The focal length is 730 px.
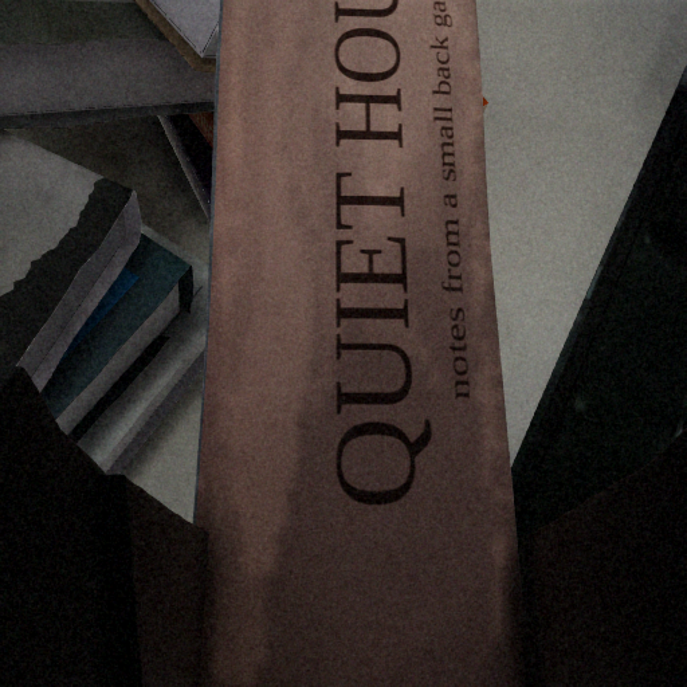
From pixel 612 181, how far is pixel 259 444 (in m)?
0.405

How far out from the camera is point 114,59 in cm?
25.9

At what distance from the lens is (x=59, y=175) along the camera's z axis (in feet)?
0.802

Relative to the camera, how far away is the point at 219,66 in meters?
0.106

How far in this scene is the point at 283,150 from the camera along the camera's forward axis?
9.9cm

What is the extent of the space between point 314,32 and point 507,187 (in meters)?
0.331

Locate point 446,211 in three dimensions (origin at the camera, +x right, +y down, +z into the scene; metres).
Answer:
(0.014, -0.018, 0.097)

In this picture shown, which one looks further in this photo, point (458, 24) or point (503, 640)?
point (458, 24)

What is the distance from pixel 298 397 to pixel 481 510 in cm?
2.5

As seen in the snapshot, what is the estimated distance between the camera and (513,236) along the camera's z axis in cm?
40.5

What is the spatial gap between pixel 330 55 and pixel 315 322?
41 millimetres

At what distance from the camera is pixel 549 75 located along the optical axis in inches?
18.31

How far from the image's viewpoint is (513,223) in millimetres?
409

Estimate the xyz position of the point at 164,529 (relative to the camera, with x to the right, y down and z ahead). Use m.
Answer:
(-0.016, 0.016, 0.065)

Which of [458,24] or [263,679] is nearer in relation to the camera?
[263,679]

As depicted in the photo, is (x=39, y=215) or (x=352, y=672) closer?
(x=352, y=672)

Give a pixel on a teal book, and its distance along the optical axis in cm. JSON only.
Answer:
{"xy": [105, 361], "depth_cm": 25.5}

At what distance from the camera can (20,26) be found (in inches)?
8.91
